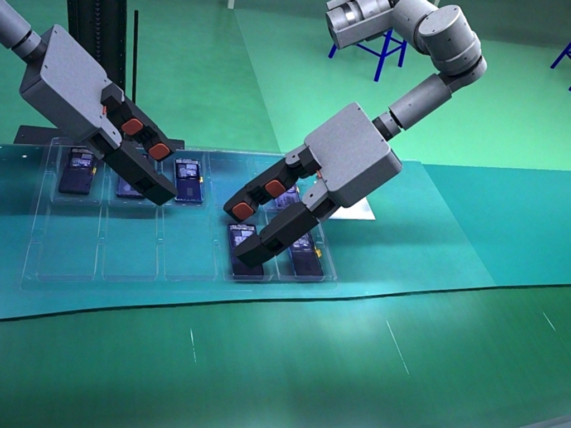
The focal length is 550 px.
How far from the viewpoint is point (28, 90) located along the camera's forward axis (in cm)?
75.5

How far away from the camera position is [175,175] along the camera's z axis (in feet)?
3.459

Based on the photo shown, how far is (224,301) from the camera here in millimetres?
875

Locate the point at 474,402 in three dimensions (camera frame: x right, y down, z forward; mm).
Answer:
(289, 288, 835)

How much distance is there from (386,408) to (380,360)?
81 mm

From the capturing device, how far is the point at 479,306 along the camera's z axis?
0.990m

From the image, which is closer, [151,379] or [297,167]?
[151,379]

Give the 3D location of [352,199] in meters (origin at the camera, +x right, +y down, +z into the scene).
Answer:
(0.102, -0.023, 0.837)

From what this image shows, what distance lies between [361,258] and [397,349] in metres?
0.191

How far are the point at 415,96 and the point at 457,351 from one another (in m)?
0.422

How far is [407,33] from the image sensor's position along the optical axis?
910 millimetres

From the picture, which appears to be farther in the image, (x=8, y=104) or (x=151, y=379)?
(x=8, y=104)

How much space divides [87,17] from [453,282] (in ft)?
3.602

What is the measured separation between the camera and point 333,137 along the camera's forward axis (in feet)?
2.970

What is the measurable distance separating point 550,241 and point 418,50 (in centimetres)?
54.7

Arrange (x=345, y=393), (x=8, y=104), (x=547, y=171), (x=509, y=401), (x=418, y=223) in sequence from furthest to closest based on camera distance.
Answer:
(x=8, y=104) → (x=547, y=171) → (x=418, y=223) → (x=509, y=401) → (x=345, y=393)

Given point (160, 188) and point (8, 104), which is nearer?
point (160, 188)

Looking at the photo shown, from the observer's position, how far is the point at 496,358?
0.908 metres

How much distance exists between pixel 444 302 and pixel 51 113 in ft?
2.358

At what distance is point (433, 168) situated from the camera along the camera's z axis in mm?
1288

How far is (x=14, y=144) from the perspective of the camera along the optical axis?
103.5cm

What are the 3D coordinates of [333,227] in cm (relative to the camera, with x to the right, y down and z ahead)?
(9.2, 2.5, 105.5)

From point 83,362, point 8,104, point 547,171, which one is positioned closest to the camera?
point 83,362
